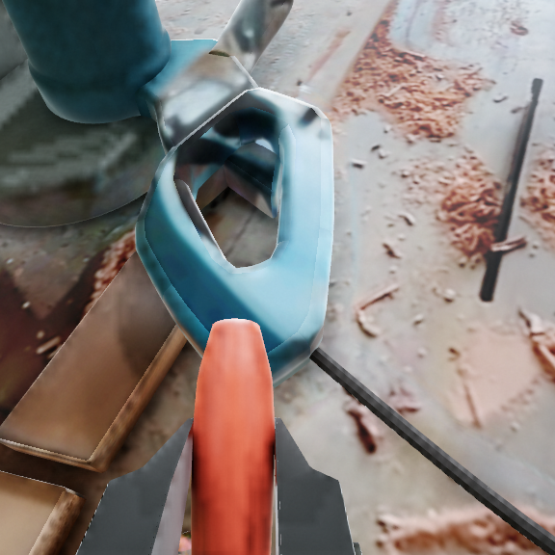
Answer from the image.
the brown block seen at <64, 424> lateral displacement relative to the gripper = left by 8.3 cm
forward distance from the fingertips along the tool axis to the brown block seen at <64, 424> = 7.3 cm
